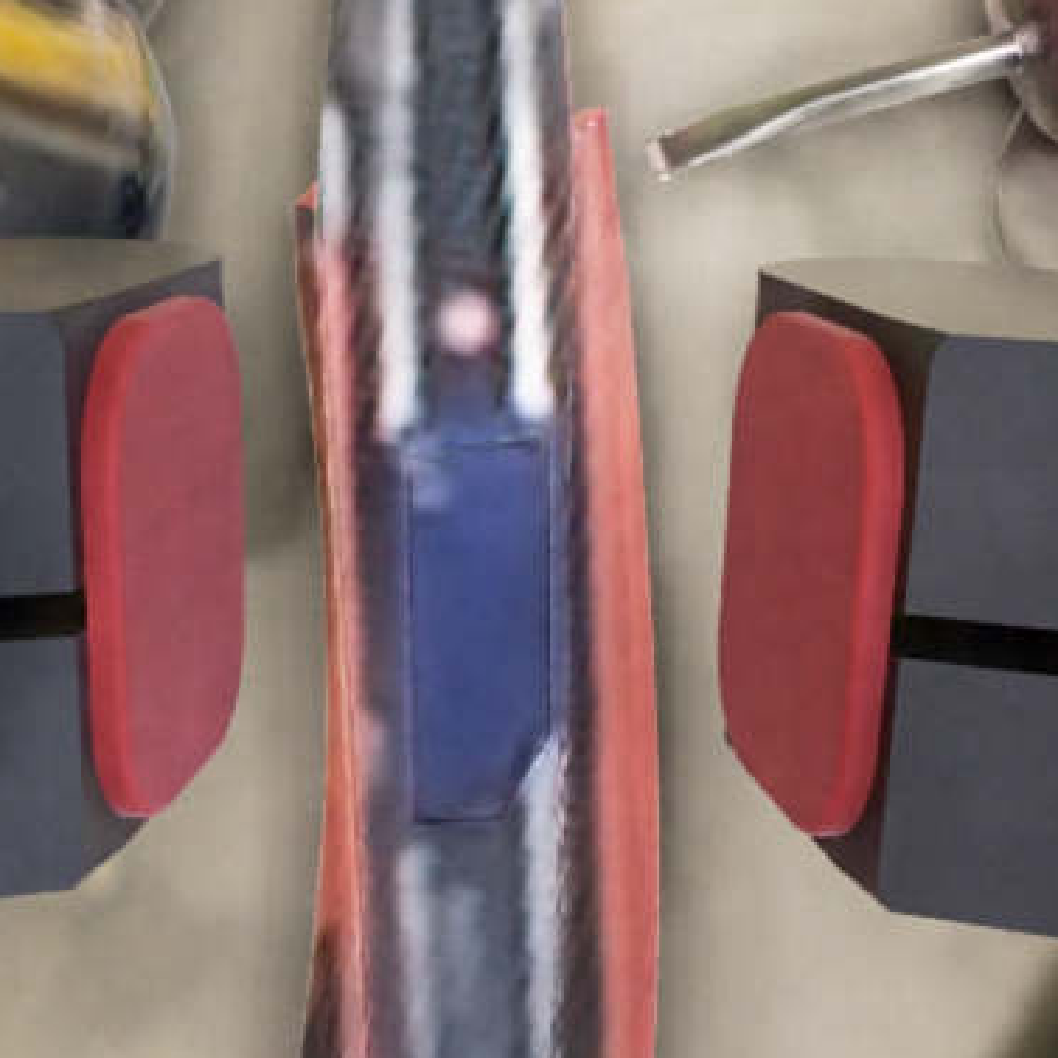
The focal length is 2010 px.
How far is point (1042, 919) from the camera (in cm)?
13.0
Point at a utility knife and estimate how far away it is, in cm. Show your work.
Location: (464, 503)
Endpoints: (326, 608), (650, 626)
Span in the image = sqrt((650 - 326)**2 + (626 - 608)**2) = 324 px
Real span ~ 2.9 cm
Depth = focal length * real span / span in the image = 2010 * 2.9 / 324 = 18.0 cm
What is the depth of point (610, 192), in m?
0.18
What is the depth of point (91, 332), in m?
0.13
